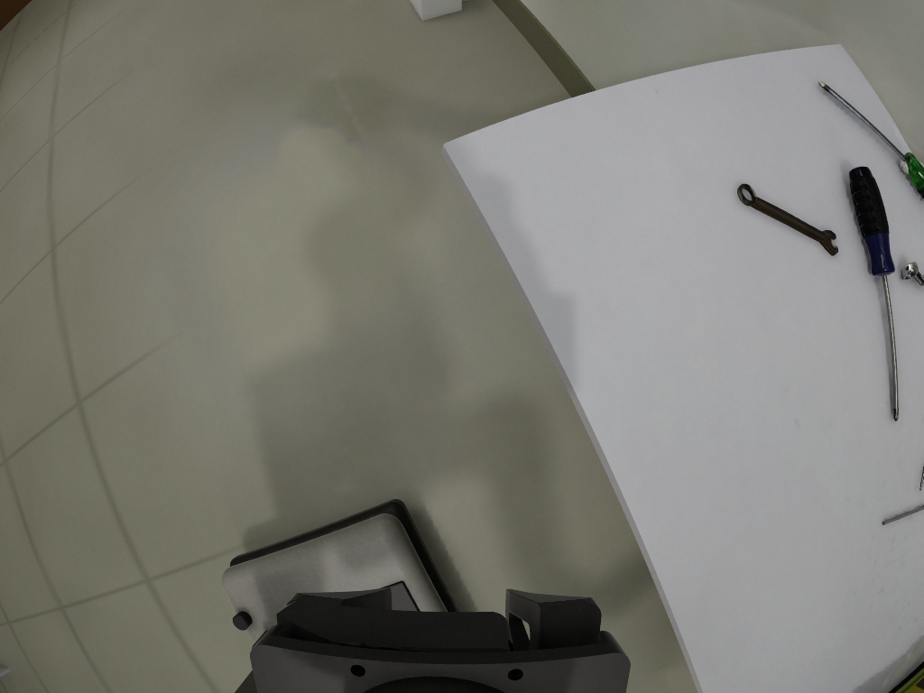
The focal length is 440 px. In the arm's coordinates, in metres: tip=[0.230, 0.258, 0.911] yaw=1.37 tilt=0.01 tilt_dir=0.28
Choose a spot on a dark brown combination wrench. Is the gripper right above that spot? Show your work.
Dark brown combination wrench: pixel (789, 218)
Spot straight below the gripper: (458, 436)
Error right in the picture ~ 0.295 m
Error up in the picture ~ 0.248 m
Picture right, in the arm's axes = (cos(yaw), sin(yaw)) = (cos(1.37), sin(1.37)) = (0.199, 0.980)
Picture up, in the arm's axes = (-sin(yaw), cos(yaw)) = (-0.980, 0.199)
Move = error right * picture right + error up * picture up = 0.295 * (0.199, 0.980) + 0.248 * (-0.980, 0.199) = (-0.184, 0.338) m
Goal = tip + move = (0.230, 0.258) + (-0.184, 0.338) = (0.046, 0.596) m
Distance to move = sqrt((-0.184)**2 + 0.338**2) = 0.385 m
Lined up (within 0.02 m)? 0.385 >= 0.02, so no
